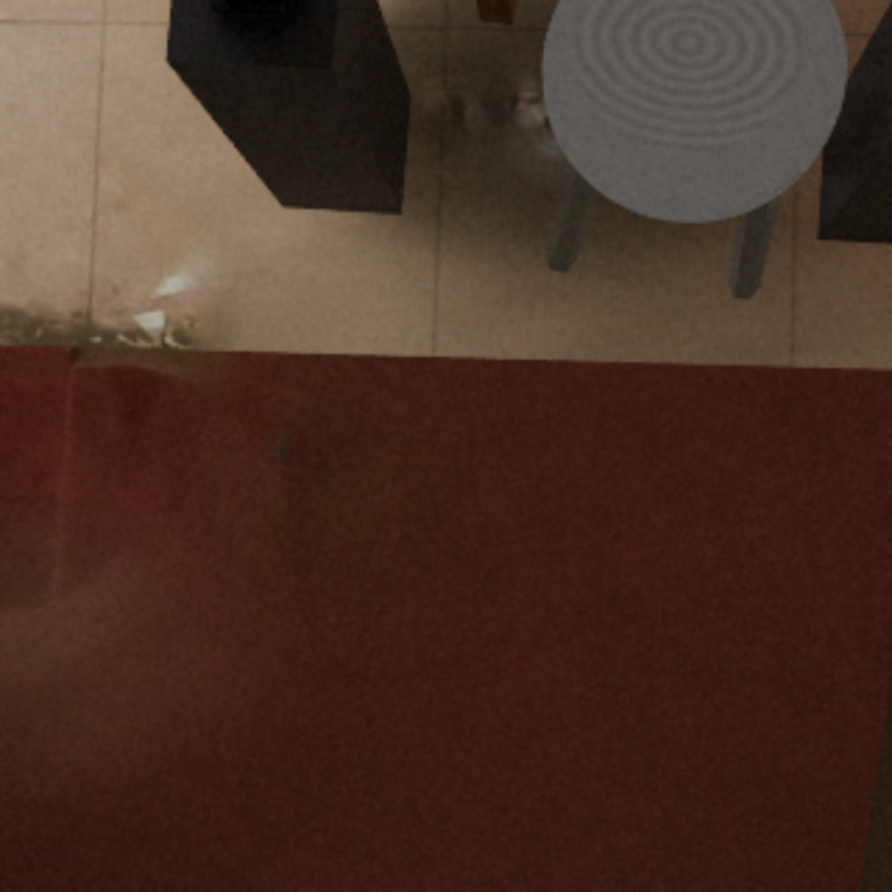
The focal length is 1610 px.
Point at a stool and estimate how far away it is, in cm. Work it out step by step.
Pixel: (756, 101)
Endpoints: (563, 149), (821, 149)
Apparent span = 821 - 563 = 258 px
Physical span ≈ 22.6 cm
Distance from the camera = focal length * physical span / apparent span = 1610 * 22.6 / 258 = 141.0 cm
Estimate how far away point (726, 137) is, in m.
1.42
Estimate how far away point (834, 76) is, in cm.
141.5
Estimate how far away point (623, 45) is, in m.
1.43
